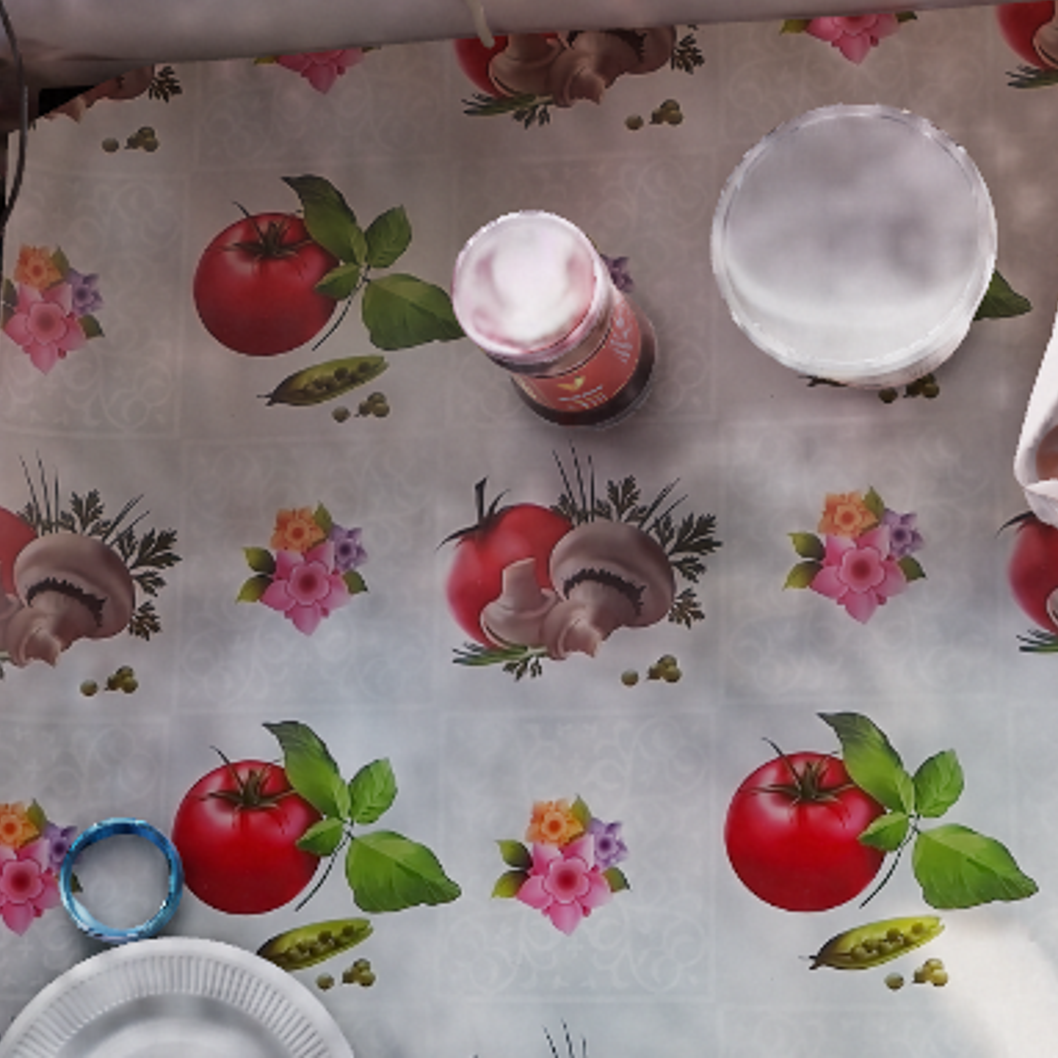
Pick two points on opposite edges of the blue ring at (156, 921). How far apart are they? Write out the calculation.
Actual size ≈ 6.0 cm
Edge pixels: (60, 881), (185, 881)
Size in the image = 185 − 60 = 125 px
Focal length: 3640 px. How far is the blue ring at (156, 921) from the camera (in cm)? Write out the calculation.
Depth = focal length × actual size ÷ size in the image = 3640 × 6.0 ÷ 125 = 174.7 cm
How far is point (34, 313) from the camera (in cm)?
169.8
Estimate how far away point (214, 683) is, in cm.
165.8
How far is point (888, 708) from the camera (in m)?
1.585
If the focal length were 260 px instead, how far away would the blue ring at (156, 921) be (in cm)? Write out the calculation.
Depth = focal length × actual size ÷ size in the image = 260 × 6.0 ÷ 125 = 12.5 cm
